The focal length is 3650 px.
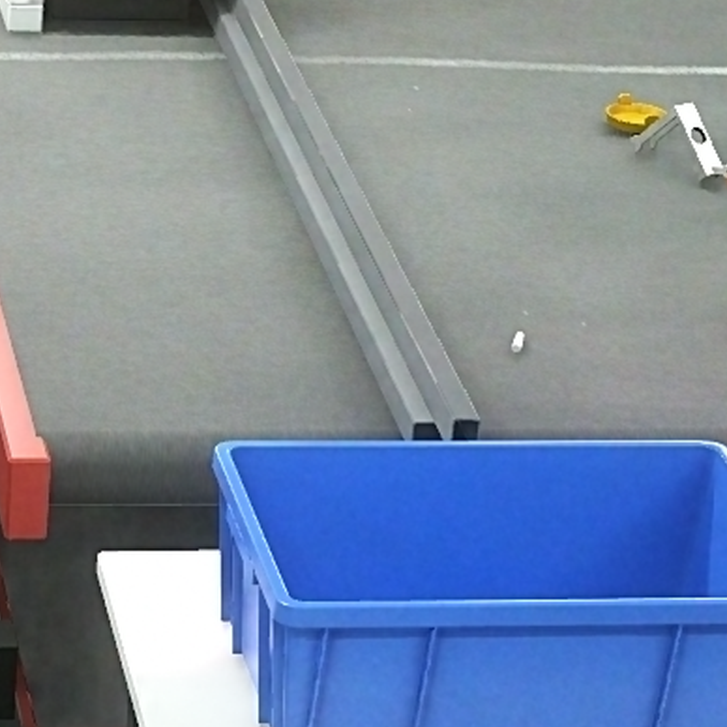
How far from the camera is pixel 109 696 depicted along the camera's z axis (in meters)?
5.023

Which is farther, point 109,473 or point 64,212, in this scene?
point 64,212

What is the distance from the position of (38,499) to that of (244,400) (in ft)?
0.945

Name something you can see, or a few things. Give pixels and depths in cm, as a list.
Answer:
- blue crate (458, 555): 370.2 cm
- white toy (688, 115): 482.4 cm
- long grey bar (310, 192): 453.3 cm

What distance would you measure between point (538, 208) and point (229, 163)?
0.405 meters

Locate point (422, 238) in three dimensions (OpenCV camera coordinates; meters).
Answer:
(0.073, -0.155, 4.531)

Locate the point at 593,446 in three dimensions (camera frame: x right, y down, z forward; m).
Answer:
(0.232, 0.084, 3.690)

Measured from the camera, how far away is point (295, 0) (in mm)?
5394

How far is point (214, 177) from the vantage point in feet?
15.316

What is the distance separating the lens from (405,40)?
5.269 metres

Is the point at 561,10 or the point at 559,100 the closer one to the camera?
the point at 559,100

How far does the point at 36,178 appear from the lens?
4610 millimetres

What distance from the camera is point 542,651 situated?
133.55 inches

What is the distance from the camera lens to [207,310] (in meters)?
4.257

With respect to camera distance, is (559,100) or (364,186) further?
(559,100)

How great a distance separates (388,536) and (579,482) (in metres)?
0.202

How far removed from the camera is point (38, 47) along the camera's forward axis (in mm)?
5093

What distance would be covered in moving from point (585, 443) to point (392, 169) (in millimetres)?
1127
